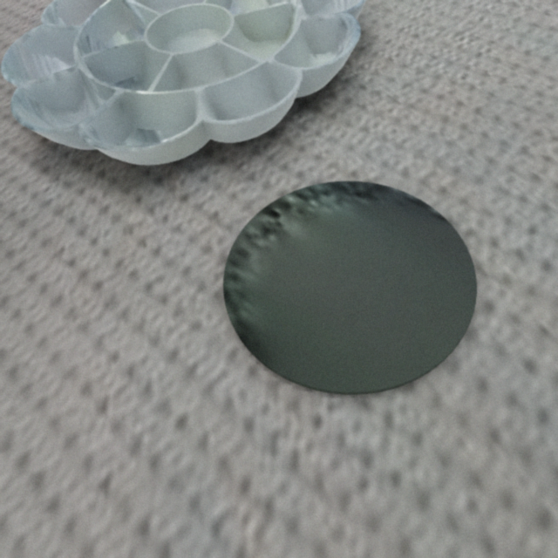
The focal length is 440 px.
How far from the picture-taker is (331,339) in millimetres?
127

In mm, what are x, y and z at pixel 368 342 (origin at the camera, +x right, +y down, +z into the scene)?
(25, 18, 125)

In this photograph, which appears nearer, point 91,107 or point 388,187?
point 388,187

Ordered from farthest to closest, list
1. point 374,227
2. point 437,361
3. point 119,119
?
point 119,119 > point 374,227 > point 437,361

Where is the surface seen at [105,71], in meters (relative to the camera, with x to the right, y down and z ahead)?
(-0.080, -0.095, 0.204)

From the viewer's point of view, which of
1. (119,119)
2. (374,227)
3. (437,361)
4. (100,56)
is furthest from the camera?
(100,56)

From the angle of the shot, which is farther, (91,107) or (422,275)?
(91,107)

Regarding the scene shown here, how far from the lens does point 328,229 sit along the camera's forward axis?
14.8 centimetres

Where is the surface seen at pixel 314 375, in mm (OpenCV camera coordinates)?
(10, 26, 122)

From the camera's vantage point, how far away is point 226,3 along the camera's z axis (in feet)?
0.754

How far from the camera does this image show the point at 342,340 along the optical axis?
0.414 feet

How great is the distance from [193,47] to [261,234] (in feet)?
0.409

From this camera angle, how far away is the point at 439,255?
0.138 m

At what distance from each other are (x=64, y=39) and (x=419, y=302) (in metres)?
0.206

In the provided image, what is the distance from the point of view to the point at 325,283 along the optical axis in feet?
0.449

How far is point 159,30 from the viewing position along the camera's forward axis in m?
0.212

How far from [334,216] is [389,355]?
2.06 inches

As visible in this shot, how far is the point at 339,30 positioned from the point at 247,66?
43mm

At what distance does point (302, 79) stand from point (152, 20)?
0.097m

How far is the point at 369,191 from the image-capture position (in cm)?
15.5

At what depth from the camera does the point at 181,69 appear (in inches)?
7.69

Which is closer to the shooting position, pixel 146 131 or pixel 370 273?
pixel 370 273
